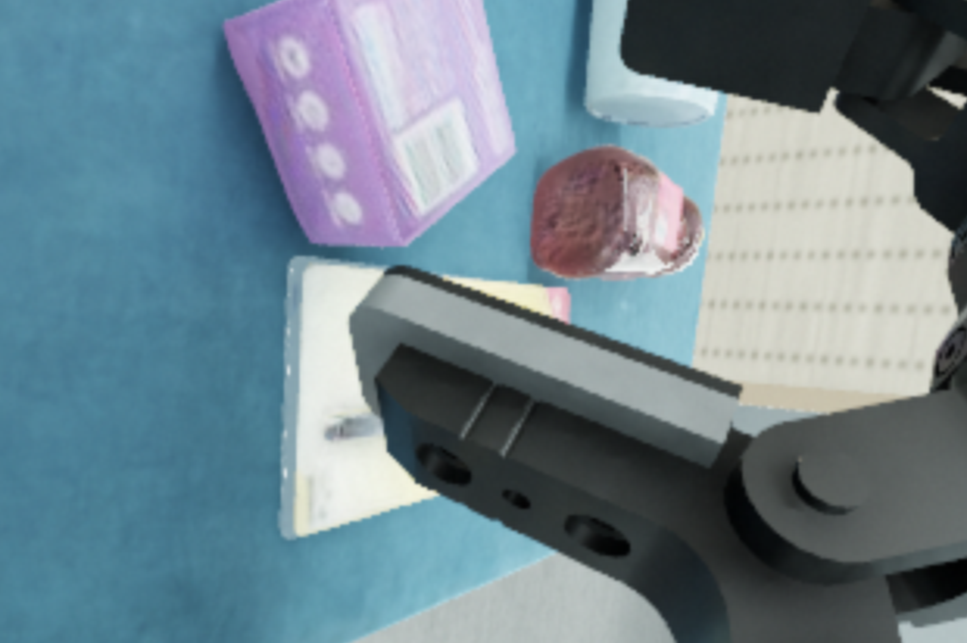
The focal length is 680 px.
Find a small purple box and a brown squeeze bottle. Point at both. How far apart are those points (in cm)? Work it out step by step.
Small purple box: pixel (397, 129), depth ≈ 18.8 cm
Brown squeeze bottle: pixel (584, 235), depth ≈ 31.7 cm
Offset in the image plane ≈ 8.3 cm
Depth offset = 31.7 - 18.8 = 12.9 cm
Straight-line distance = √(offset in the image plane² + depth offset²) = √(8.3² + 12.9²) = 15.3 cm
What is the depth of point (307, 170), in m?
0.203
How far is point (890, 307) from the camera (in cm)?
70.6
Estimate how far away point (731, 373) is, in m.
0.795
